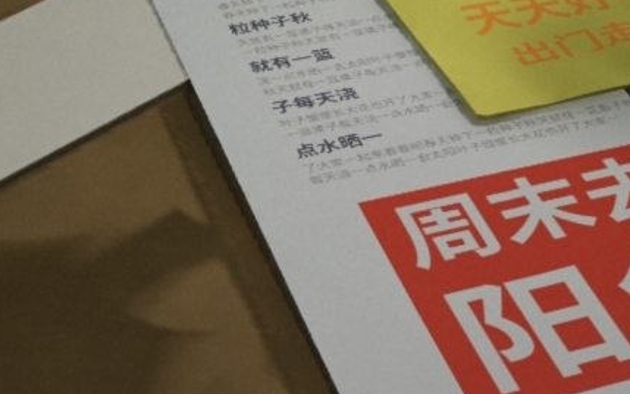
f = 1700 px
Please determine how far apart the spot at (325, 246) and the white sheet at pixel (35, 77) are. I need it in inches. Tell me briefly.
Roughly 3.6 inches in a straight line.
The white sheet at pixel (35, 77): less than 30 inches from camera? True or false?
True
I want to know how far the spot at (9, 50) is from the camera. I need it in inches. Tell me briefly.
Estimated at 15.7 inches.
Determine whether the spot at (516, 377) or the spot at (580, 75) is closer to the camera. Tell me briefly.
The spot at (516, 377), I think.
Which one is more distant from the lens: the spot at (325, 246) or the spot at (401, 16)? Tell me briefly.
The spot at (401, 16) is the more distant one.
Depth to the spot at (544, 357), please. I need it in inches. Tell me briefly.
Somewhere near 12.4 inches.
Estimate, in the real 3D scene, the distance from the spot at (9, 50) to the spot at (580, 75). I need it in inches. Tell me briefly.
Roughly 5.2 inches in a straight line.
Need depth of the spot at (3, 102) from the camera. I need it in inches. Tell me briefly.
Looks like 15.1 inches.
